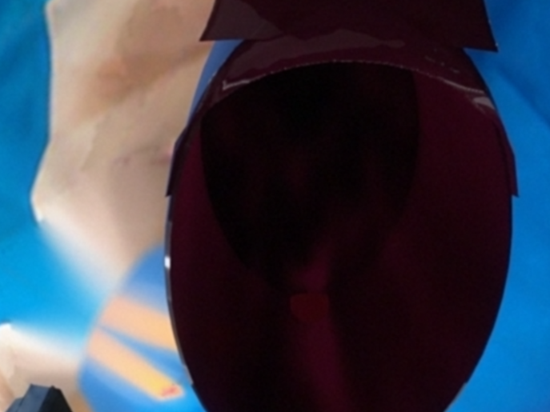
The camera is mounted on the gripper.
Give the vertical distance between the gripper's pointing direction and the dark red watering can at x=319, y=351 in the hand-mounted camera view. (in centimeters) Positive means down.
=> +7.6
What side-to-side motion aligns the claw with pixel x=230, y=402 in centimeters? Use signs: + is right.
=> -2.6
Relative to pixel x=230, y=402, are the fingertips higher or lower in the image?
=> higher
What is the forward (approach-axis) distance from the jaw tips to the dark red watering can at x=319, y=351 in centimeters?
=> 7.6
